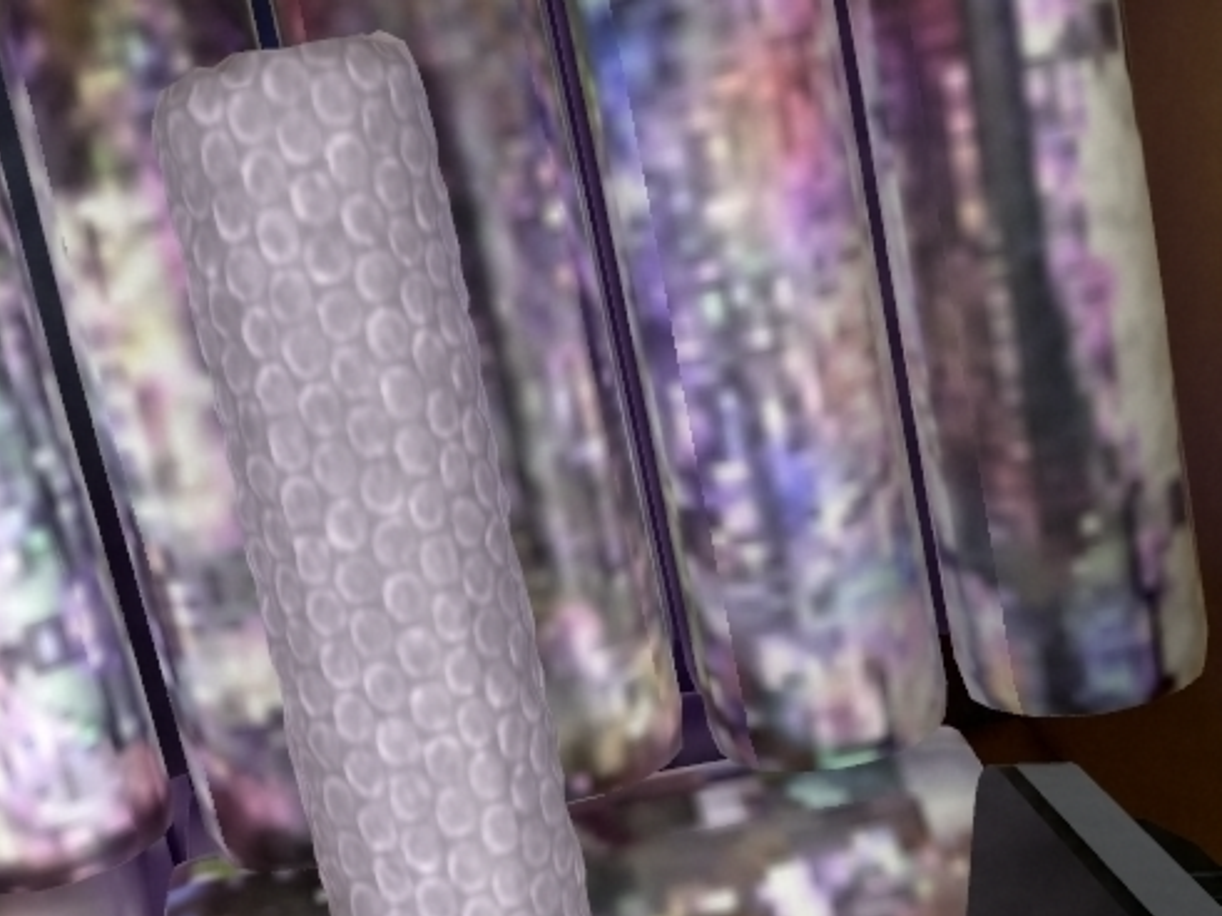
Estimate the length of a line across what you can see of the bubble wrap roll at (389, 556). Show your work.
Actual size ≈ 6.3 cm
Edges: (256, 587), (509, 530)
Size in pixels = sqrt((509 - 256)^2 + (587 - 530)^2) = 259 px
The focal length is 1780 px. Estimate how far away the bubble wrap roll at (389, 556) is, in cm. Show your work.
Distance from the camera = focal length * actual size / size in pixels = 1780 * 6.3 / 259 = 43.3 cm
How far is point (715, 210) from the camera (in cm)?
46.1
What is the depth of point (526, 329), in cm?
46.5
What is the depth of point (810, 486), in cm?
47.5
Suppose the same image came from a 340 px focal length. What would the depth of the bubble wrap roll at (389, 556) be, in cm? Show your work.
Distance from the camera = focal length * actual size / size in pixels = 340 * 6.3 / 259 = 8.3 cm
